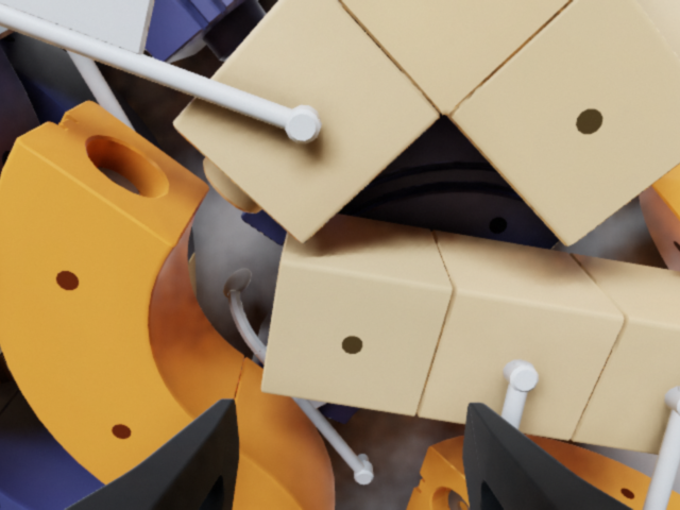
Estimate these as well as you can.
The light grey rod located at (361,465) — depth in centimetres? I'd say 17.3 cm.
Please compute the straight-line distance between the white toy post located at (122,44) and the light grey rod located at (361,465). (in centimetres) That's roughly 13.6 cm.
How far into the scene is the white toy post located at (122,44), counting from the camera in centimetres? I'd estimate 9.1 cm.
